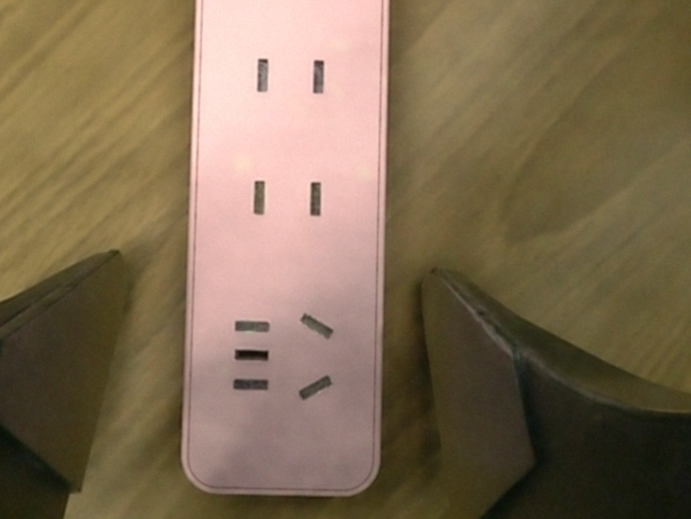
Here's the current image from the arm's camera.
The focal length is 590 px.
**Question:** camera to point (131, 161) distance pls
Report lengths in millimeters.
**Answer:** 160mm

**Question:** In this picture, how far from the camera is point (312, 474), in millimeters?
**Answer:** 130mm

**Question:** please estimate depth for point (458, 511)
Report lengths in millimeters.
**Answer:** 123mm

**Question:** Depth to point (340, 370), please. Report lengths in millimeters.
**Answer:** 132mm

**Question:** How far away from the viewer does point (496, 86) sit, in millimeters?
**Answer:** 168mm

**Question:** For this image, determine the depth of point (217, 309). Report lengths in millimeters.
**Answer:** 131mm

